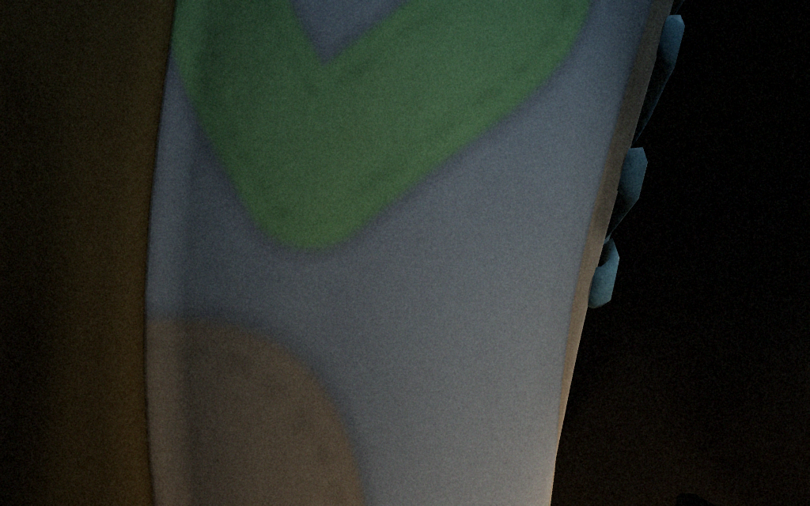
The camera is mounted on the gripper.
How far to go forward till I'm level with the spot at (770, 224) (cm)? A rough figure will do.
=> Approximately 8 cm
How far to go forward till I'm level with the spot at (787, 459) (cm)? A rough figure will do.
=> Approximately 6 cm
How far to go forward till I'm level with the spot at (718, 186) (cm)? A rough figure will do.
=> Approximately 9 cm
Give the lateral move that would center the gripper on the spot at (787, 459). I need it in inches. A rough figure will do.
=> 5 in to the right
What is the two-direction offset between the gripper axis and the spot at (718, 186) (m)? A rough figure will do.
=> 0.09 m to the right and 0.04 m up
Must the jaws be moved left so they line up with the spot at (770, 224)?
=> No
